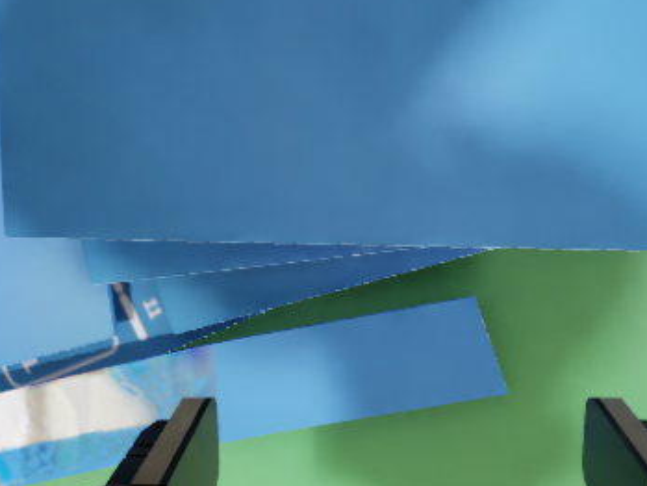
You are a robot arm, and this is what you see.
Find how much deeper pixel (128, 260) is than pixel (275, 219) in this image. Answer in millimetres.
34
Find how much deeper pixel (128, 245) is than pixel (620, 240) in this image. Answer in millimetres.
38
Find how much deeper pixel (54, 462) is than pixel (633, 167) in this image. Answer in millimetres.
70
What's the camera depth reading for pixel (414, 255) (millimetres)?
270
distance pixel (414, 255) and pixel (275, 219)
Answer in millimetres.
71
